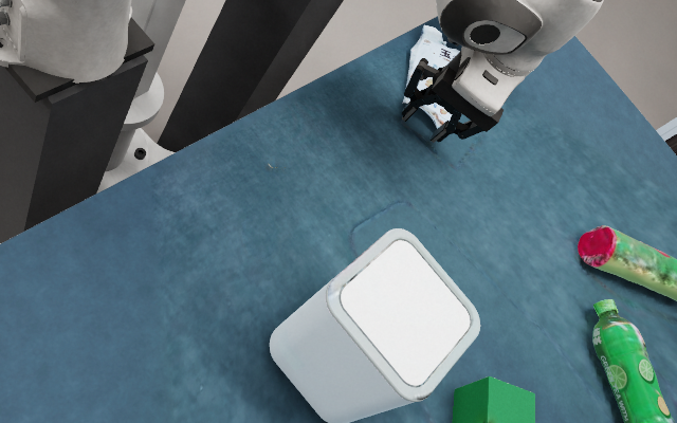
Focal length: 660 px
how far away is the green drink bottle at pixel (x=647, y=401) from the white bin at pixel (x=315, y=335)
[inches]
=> 21.0
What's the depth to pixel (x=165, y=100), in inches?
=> 66.9
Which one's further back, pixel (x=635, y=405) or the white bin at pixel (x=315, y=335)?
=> pixel (x=635, y=405)
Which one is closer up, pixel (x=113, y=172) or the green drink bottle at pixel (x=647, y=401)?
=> green drink bottle at pixel (x=647, y=401)
